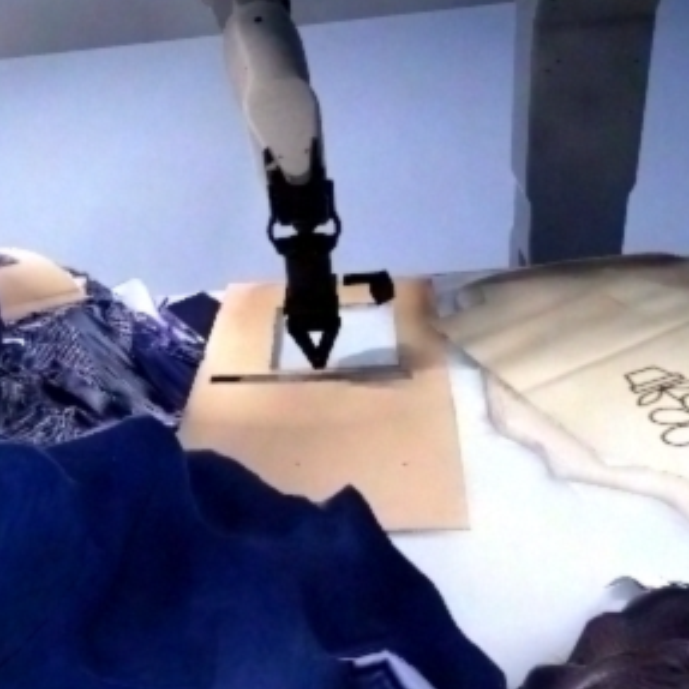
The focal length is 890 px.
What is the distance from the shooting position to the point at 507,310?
4.215ft

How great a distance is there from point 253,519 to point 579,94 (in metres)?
1.12

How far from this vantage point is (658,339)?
117.7cm

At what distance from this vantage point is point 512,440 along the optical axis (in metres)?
1.03

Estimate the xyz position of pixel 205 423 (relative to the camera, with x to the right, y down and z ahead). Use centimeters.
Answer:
(-17.2, 10.0, 108.9)

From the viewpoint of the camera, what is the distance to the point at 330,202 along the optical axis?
1.08m

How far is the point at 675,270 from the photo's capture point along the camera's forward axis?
136.0 cm

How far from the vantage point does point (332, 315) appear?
112.7 cm

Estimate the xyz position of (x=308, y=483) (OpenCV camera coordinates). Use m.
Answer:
(-0.041, 0.156, 0.975)

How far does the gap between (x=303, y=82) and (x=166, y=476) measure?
0.69m

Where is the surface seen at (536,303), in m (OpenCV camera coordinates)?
(0.267, -0.050, 1.296)

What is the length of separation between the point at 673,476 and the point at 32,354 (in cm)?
69.5

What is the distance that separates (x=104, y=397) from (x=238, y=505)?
0.42 m

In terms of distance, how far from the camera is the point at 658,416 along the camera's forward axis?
1.02 meters

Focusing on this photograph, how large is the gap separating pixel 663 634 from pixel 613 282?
75.6 cm

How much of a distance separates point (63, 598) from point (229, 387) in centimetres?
68.4

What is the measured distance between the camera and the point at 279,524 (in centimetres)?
62.6

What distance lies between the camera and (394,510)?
0.93 m
